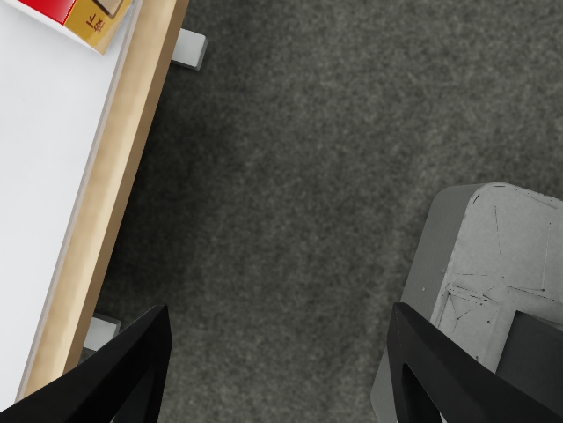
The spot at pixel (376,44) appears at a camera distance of 93.7 centimeters.
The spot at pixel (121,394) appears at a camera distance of 8.2 centimeters.
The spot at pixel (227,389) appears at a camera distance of 96.5 centimeters.
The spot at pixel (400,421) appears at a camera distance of 10.0 centimeters.
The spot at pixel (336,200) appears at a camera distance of 94.7 centimeters.
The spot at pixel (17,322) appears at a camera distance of 31.0 centimeters.
